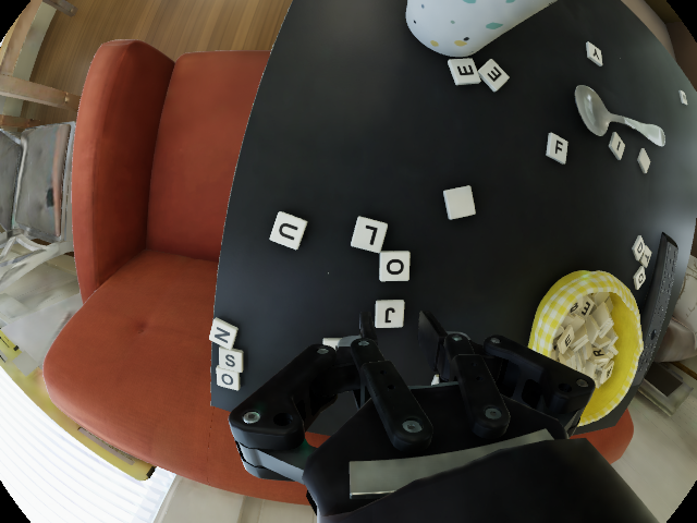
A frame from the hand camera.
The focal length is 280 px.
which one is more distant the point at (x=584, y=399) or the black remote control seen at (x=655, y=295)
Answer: black remote control seen at (x=655, y=295)
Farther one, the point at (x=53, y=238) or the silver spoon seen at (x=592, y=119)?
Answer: point at (x=53, y=238)
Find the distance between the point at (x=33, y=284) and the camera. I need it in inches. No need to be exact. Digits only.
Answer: 26
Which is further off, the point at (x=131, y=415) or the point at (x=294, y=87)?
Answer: point at (x=131, y=415)
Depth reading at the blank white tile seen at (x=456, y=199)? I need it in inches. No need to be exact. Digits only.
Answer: 7
